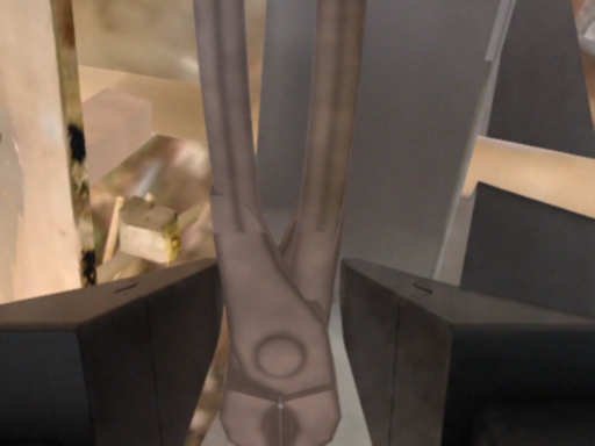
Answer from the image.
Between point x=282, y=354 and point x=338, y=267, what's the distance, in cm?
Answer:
16.2 centimeters.
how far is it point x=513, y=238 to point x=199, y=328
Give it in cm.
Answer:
50.9 centimeters.
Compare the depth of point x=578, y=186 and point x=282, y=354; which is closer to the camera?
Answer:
Point x=282, y=354.
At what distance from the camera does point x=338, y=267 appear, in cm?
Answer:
29.7 centimeters.
